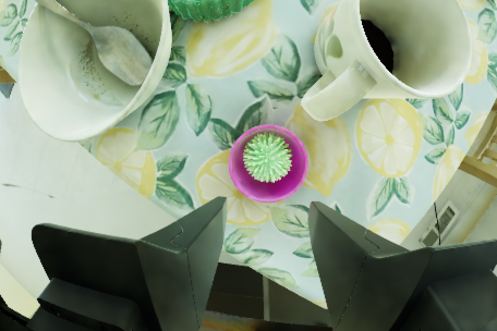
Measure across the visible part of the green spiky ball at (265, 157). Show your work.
Real size ≈ 3.6 cm
Edge pixels: (245, 164), (290, 149)
Apparent size = √((290 - 245)² + (164 - 149)²) = 47 px
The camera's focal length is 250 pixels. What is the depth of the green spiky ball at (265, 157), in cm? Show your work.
Depth = focal length · real size / apparent size = 250 · 3.6 / 47 = 19.1 cm
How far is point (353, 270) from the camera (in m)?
0.066
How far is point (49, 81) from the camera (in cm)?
15.8
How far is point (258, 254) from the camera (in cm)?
24.1
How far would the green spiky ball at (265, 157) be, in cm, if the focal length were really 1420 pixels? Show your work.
Depth = focal length · real size / apparent size = 1420 · 3.6 / 47 = 108.8 cm
